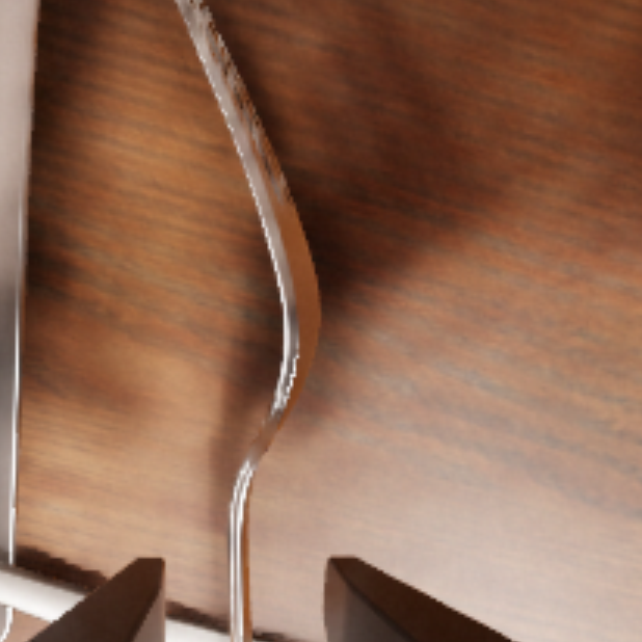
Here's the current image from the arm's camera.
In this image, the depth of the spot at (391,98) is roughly 12.2 cm.
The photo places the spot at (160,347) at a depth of 11.9 cm.
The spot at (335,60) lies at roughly 12.0 cm from the camera.
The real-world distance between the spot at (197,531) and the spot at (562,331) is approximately 7.1 cm.
